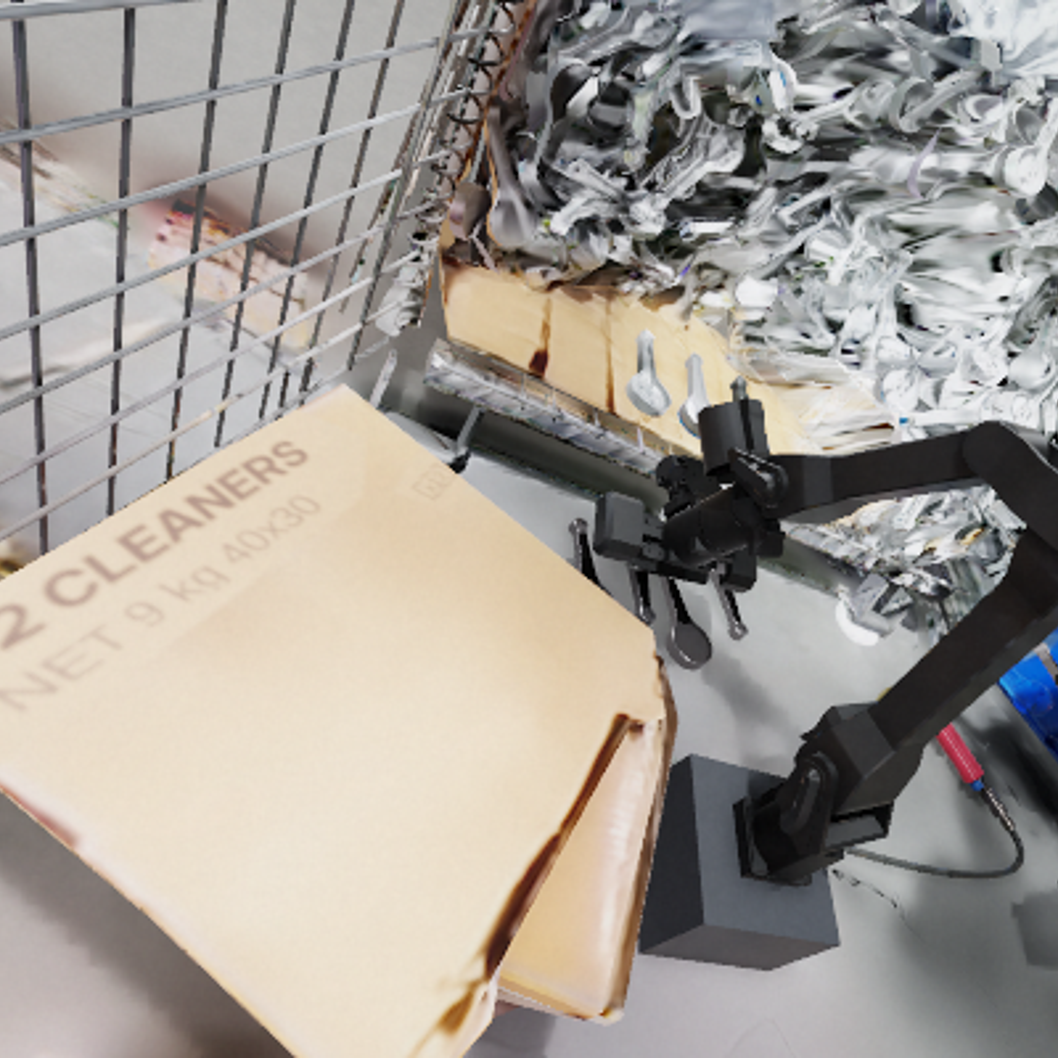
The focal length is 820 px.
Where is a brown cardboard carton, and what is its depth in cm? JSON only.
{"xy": [429, 683], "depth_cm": 47.6}
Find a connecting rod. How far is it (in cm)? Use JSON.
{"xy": [683, 636], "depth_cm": 92.8}
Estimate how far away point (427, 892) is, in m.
0.41
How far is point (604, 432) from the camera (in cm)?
90.8
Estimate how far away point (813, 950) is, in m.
0.70
